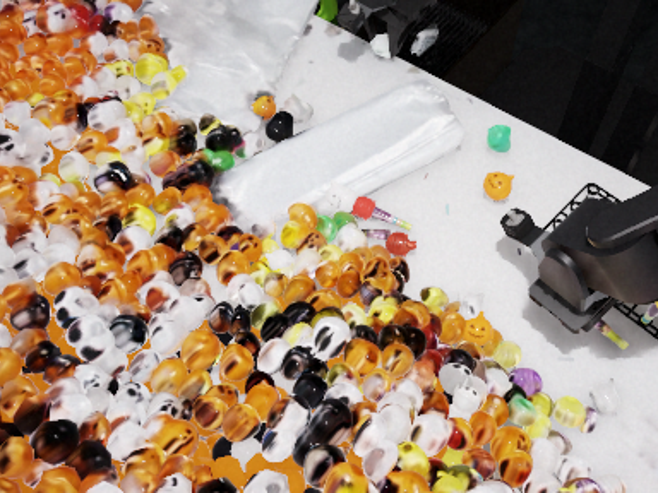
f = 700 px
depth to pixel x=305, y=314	75 centimetres
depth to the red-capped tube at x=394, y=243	83 centimetres
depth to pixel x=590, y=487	68 centimetres
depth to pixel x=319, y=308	76 centimetres
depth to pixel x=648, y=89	113 centimetres
